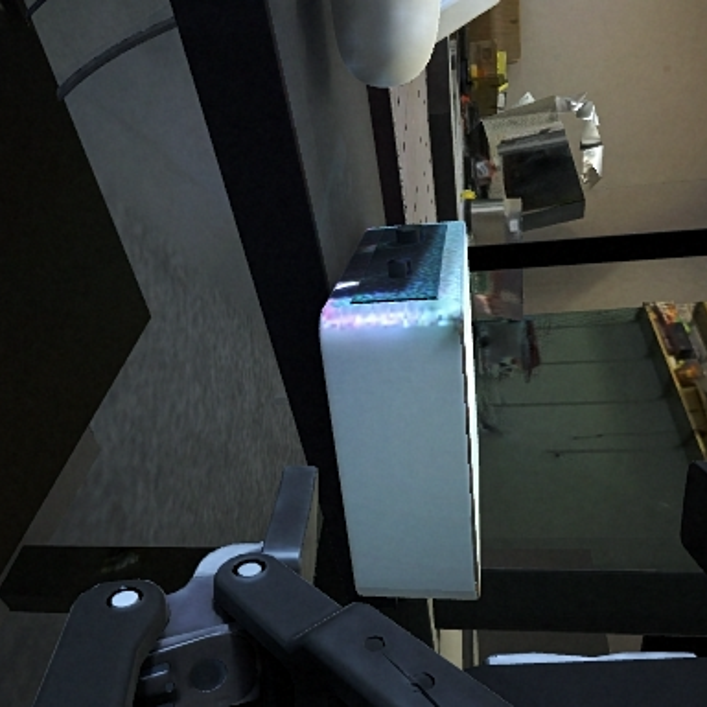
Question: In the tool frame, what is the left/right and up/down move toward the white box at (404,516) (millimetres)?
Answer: To line the gripper up with the white box at (404,516) in its own frame, it should move 16 mm left and 40 mm down.

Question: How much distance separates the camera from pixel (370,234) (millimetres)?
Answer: Pixel (370,234) appears at a camera distance of 294 mm.

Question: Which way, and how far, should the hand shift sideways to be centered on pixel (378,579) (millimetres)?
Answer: The lateral move that lines the hand up with pixel (378,579) is 24 mm left.

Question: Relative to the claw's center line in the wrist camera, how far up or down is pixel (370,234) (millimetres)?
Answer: The tool-frame vertical offset from the gripper line to pixel (370,234) comes out to 40 mm up.

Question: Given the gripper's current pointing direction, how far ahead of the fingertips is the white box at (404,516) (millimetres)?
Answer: Along the tool axis, the white box at (404,516) sits beyond the tool tip by 49 mm.

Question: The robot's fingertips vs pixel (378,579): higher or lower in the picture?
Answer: In the picture, the robot's fingertips appear higher than pixel (378,579).

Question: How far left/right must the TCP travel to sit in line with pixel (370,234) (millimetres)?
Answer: The TCP must translate sideways to align with pixel (370,234), by 25 mm left.

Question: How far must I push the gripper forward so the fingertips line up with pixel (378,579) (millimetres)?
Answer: Ignoring sideways offset, pixel (378,579) is ahead of the fingertips along the gripper's pointing direction by 54 mm.

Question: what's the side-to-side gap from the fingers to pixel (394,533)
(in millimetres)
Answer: The left/right displacement of pixel (394,533) relative to the tool tip is 19 mm left.

